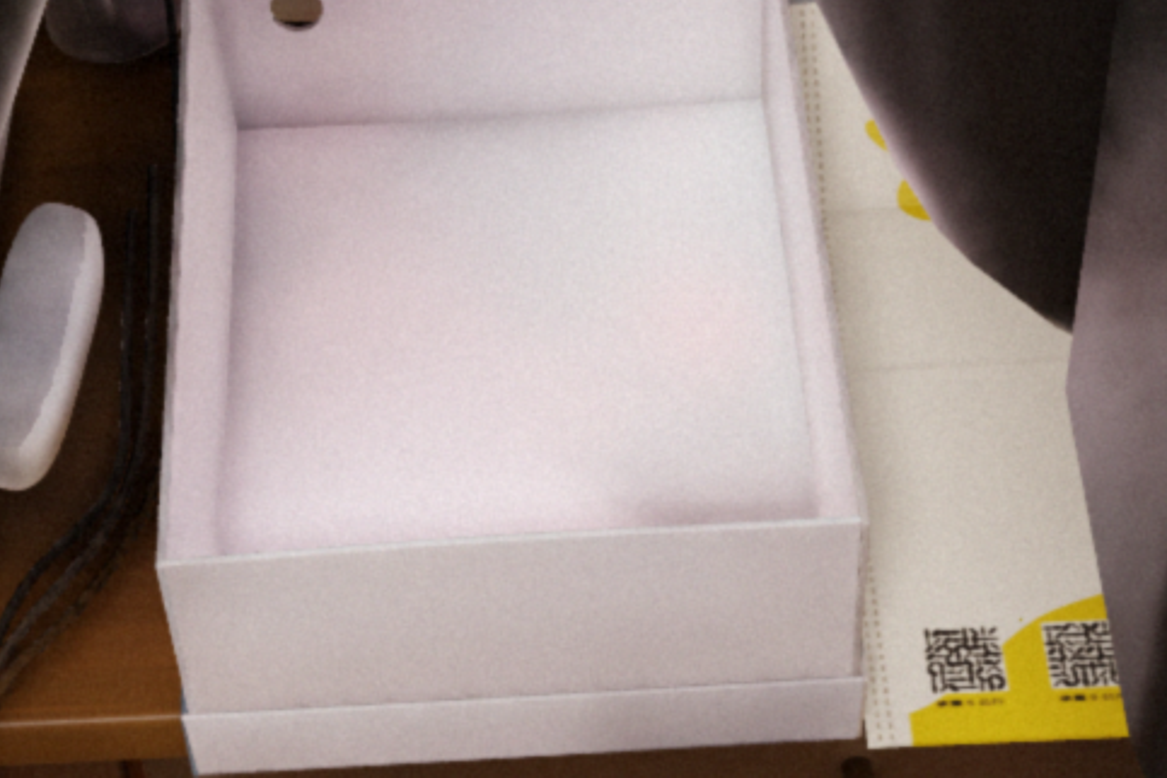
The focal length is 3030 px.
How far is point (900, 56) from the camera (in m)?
0.511
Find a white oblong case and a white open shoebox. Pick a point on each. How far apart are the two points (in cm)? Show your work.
White oblong case: pixel (6, 416), depth ≈ 96.5 cm
White open shoebox: pixel (445, 295), depth ≈ 104.3 cm
Difference in the image plane ≈ 14.5 cm
Depth difference = 104.3 - 96.5 = 7.8 cm
Straight-line distance = √(difference in the image plane² + depth difference²) = √(14.5² + 7.8²) = 16.5 cm
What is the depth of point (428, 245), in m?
1.059
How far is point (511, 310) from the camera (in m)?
1.036
